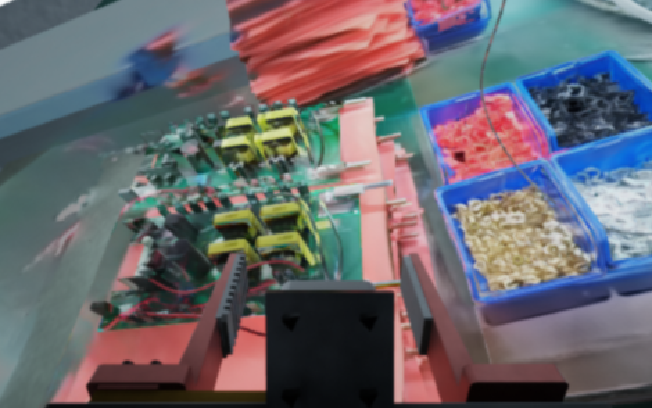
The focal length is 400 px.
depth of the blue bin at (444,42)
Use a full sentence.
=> By my estimate, the blue bin at (444,42) is 27.5 inches from the camera.
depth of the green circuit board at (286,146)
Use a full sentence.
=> By my estimate, the green circuit board at (286,146) is 16.9 inches from the camera.
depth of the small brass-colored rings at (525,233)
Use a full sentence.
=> By my estimate, the small brass-colored rings at (525,233) are 16.6 inches from the camera.
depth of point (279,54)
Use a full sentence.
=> By my estimate, point (279,54) is 25.9 inches from the camera.
